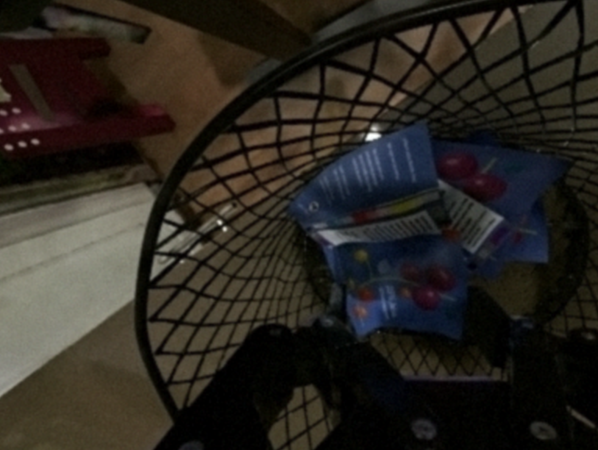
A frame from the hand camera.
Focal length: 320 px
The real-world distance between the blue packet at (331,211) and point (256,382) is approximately 78 millimeters.
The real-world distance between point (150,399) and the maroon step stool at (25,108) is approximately 983 millimeters.
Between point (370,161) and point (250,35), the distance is 644 millimeters.
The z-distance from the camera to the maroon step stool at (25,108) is 999 millimeters.
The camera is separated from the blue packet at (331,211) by 144 millimeters.
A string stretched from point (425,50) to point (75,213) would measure 1116 millimeters.
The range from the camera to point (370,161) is 123 millimeters.
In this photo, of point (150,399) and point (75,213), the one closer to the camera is point (150,399).
